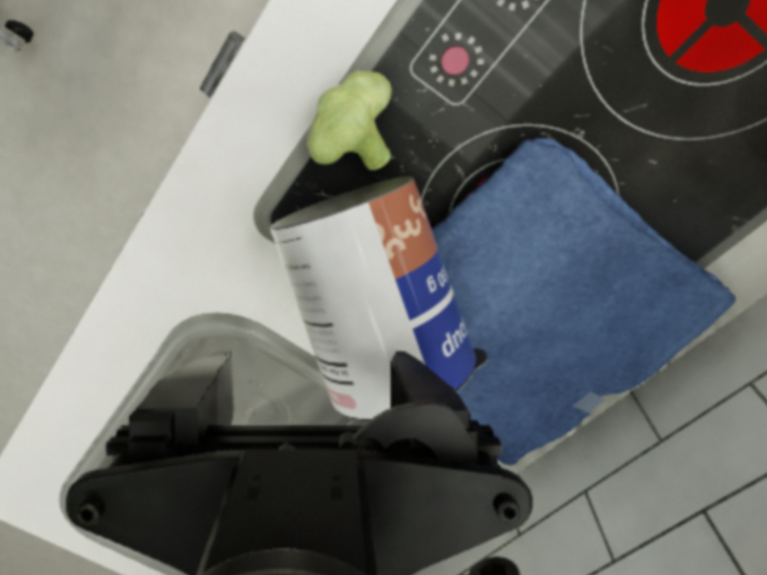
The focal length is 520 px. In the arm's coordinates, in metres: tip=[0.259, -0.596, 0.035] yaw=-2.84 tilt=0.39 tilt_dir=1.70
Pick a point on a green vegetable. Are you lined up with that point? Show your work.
Green vegetable: at (340, 125)
Where the gripper would land: (318, 335)
Error right in the picture ≈ 0.006 m
Error up in the picture ≈ 0.074 m
Picture right, in the arm's axes = (cos(yaw), sin(yaw)) = (cos(-2.84), sin(-2.84)) = (-0.955, -0.297)
Picture up, in the arm's axes = (-sin(yaw), cos(yaw)) = (0.297, -0.955)
Move = error right × picture right + error up × picture up = 0.006 × (-0.955, -0.297) + 0.074 × (0.297, -0.955) = (0.016, -0.072) m
Goal = tip + move = (0.259, -0.596) + (0.016, -0.072) = (0.275, -0.668) m
Length of the move = √(0.016² + (-0.072)²) = 0.074 m
Lined up (within 0.02 m)? 0.074 ≥ 0.02, so no
